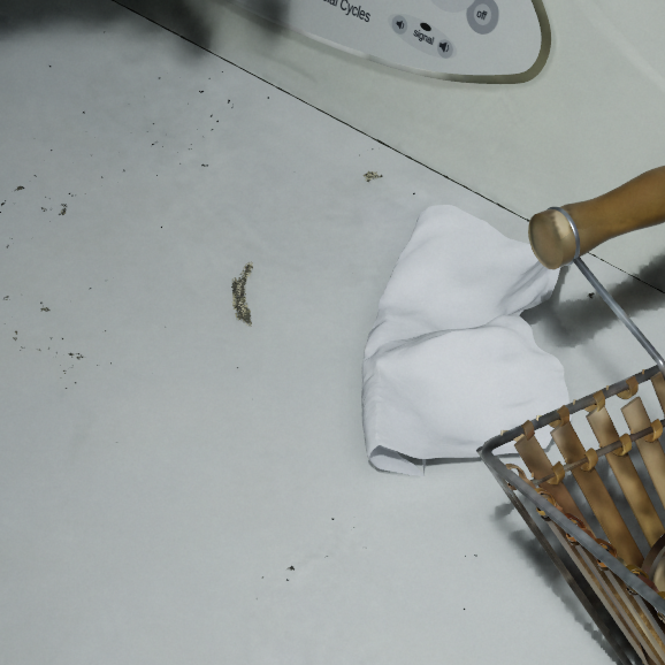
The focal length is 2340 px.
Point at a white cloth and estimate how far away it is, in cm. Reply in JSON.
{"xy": [441, 383], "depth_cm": 97.1}
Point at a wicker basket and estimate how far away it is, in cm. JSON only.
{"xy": [616, 582], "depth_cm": 79.3}
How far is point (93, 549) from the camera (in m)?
0.916
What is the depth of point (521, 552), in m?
0.919
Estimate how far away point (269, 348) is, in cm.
101.1
